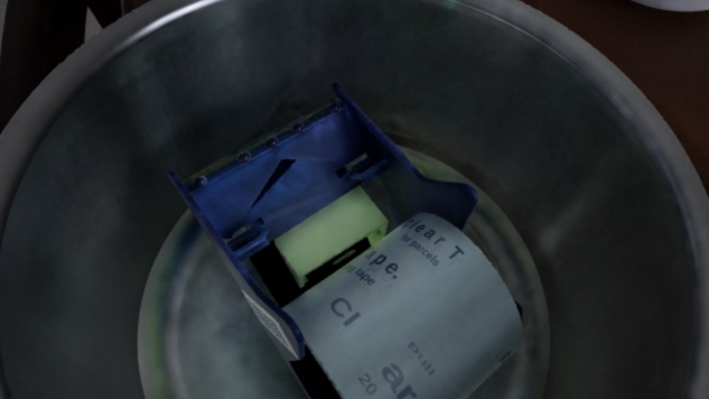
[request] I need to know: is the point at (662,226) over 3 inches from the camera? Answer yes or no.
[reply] Yes.
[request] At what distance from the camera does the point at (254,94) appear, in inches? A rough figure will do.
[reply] 7 inches.
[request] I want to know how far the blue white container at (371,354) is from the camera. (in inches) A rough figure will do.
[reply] 5 inches.
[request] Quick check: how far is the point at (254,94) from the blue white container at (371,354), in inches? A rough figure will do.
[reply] 4 inches.
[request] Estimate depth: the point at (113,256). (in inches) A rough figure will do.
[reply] 6 inches.
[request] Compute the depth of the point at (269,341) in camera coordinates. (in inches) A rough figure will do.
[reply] 7 inches.
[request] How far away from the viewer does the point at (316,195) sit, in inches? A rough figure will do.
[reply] 6 inches.
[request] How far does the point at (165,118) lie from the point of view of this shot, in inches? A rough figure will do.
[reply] 6 inches.
